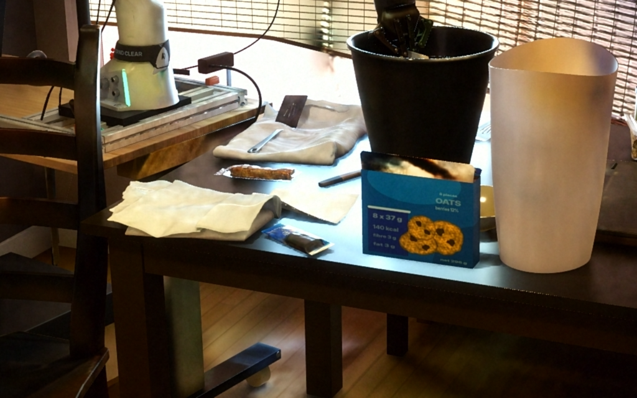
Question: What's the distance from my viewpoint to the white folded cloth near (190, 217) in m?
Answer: I'd estimate 2.24 m.

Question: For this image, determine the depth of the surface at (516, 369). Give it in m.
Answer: I'd estimate 3.40 m.

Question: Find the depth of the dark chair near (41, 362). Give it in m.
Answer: The camera is 2.46 m from the dark chair near (41, 362).

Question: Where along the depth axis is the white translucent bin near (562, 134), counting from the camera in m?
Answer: The depth is 1.92 m.

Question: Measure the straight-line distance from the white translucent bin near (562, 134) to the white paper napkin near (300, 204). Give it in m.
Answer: Somewhere around 0.60 m.

